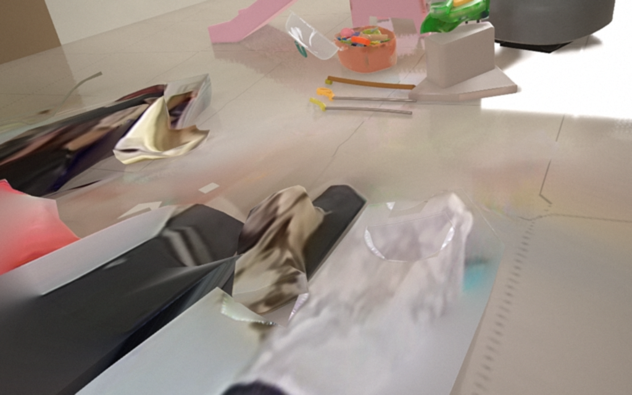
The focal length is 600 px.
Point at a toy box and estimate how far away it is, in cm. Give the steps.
Pixel: (384, 57)
Edges: (289, 34), (396, 54)
Span in the image = √((396 - 289)² + (54 - 34)²) = 109 px
Actual span ≈ 54.3 cm
Depth = focal length · actual span / span in the image = 600 · 54.3 / 109 = 298.9 cm
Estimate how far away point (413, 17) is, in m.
3.390
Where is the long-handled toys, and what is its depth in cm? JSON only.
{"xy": [331, 94], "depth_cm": 278.6}
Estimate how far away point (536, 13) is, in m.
2.716
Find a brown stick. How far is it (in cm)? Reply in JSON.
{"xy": [403, 87], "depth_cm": 273.0}
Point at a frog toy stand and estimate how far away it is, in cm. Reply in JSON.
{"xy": [459, 72], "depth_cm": 260.0}
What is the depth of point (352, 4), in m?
3.501
